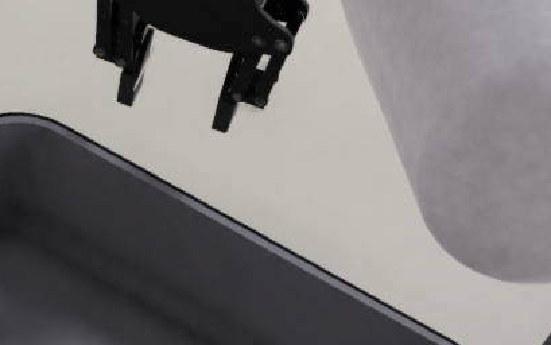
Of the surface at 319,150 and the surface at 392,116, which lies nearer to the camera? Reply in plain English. Of the two, the surface at 319,150 and the surface at 392,116, the one nearest the camera is the surface at 392,116.
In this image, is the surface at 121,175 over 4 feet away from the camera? yes
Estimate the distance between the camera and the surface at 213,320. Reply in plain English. By my estimate, the surface at 213,320 is 5 feet from the camera.
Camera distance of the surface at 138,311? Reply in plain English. The image puts the surface at 138,311 at a depth of 5 feet.
